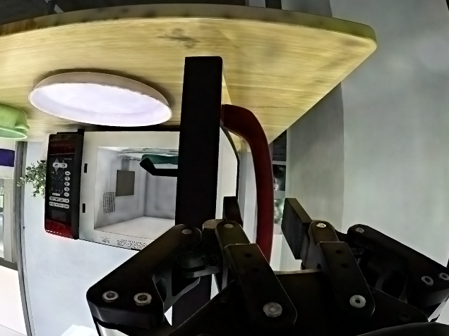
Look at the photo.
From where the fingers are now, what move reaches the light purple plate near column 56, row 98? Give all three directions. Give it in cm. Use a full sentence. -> The move is 30.6 cm left, 6.4 cm up and 29.5 cm forward.
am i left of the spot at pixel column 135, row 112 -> No.
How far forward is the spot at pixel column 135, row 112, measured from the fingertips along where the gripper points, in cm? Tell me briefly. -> Looks like 37.3 cm.
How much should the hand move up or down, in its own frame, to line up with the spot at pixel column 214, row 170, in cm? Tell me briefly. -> Shift 1.8 cm up.
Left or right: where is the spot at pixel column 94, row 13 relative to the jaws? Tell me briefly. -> Left, I think.
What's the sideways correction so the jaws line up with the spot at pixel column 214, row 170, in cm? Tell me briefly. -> 2.7 cm left, approximately.
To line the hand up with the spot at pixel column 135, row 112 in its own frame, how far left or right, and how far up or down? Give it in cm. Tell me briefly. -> Go 17.7 cm left and 2.7 cm up.
